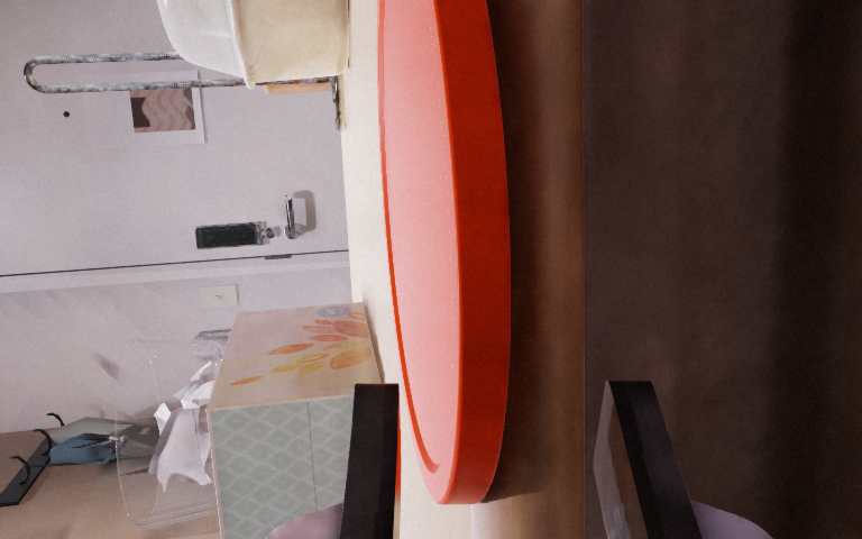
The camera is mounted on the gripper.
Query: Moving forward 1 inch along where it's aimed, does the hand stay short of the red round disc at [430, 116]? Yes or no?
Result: yes
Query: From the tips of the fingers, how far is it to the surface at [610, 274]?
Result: about 2.3 inches
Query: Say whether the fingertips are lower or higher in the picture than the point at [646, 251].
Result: lower
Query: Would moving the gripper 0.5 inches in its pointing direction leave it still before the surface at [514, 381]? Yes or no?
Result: yes
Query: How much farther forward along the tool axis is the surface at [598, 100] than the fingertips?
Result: about 2.5 inches
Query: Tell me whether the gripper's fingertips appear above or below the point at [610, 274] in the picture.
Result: below
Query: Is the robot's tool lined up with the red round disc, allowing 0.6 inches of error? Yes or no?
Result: no
